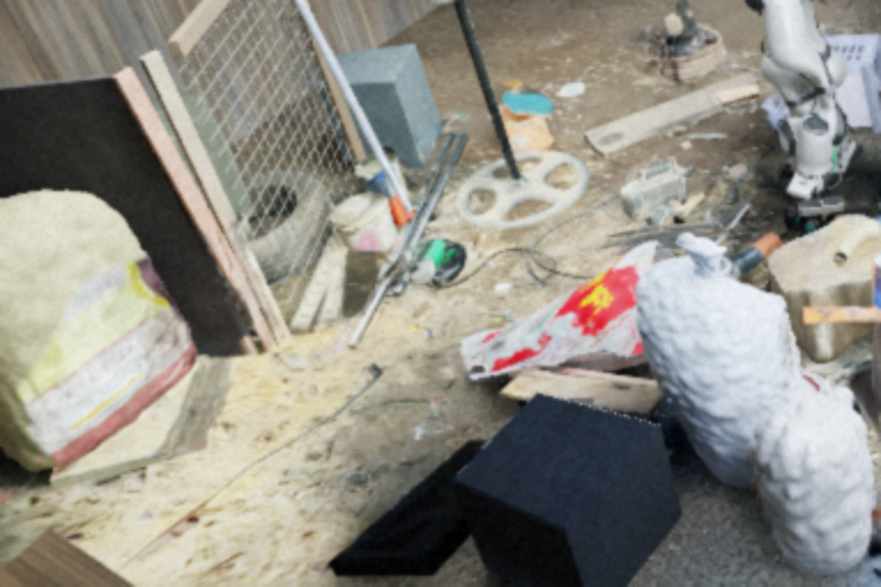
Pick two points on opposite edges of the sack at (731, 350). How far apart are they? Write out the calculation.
Physical span ≈ 31.3 cm
Edges: (671, 401), (786, 306)
Span in pixels = √((786 − 671)² + (401 − 306)²) = 149 px
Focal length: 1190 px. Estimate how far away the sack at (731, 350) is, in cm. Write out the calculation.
Distance = focal length × physical span / span in pixels = 1190 × 31.3 / 149 = 250.0 cm
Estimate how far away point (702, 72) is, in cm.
426.5
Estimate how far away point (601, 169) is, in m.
3.884
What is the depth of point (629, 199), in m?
3.518
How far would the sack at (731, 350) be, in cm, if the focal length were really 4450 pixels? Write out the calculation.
Distance = focal length × physical span / span in pixels = 4450 × 31.3 / 149 = 934.8 cm
